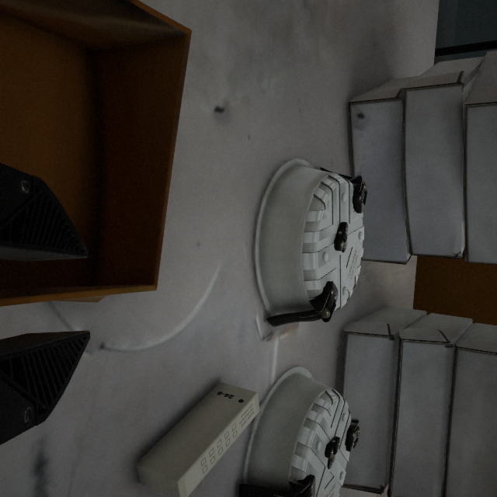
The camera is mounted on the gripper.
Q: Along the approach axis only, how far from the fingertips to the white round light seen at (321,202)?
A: Along where the gripper points, the separation between its tips and the white round light seen at (321,202) is 214 mm.
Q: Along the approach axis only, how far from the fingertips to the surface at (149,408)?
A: Along where the gripper points, the separation between its tips and the surface at (149,408) is 122 mm.
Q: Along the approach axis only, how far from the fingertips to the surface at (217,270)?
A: Along where the gripper points, the separation between its tips and the surface at (217,270) is 172 mm.
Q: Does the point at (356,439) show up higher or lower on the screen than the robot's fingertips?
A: In the camera image, the point at (356,439) appears lower than the robot's fingertips.
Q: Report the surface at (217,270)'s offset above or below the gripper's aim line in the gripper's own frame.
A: For the arm to point straight at the surface at (217,270), its up/down shift in the tool frame is 14 mm up.
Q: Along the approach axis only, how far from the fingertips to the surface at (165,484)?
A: Along where the gripper points, the separation between its tips and the surface at (165,484) is 107 mm.
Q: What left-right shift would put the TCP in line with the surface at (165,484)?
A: To line the gripper up with the surface at (165,484), it needs to move 20 mm right.
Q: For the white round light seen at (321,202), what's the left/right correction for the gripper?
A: Measured left/right from the fingertips, the white round light seen at (321,202) sits 126 mm right.
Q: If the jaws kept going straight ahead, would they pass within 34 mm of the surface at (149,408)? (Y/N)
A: N
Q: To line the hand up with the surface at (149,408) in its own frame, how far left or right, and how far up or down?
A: The sideways and vertical offset from the gripper's axis to the surface at (149,408) is 5 mm right and 78 mm down.
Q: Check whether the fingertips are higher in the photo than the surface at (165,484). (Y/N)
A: Y.
